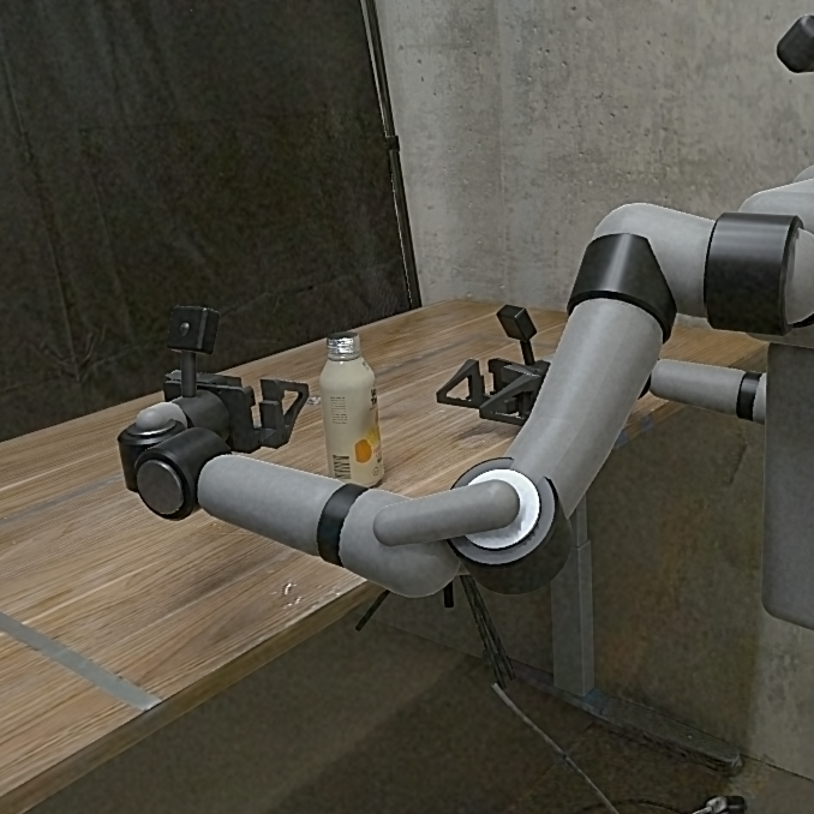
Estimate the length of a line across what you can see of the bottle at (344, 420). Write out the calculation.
Real size: about 6.5 cm
Endpoints: (323, 422), (378, 417)
Apparent size = sqrt((378 - 323)^2 + (422 - 417)^2) = 55 px
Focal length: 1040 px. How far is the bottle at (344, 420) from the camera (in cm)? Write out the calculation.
Distance = focal length * real size / apparent size = 1040 * 6.5 / 55 = 122.9 cm
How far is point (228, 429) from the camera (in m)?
0.993
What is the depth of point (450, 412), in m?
1.507
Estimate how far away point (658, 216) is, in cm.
84.6
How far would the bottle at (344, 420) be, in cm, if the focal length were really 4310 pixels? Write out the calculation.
Distance = focal length * real size / apparent size = 4310 * 6.5 / 55 = 509.4 cm
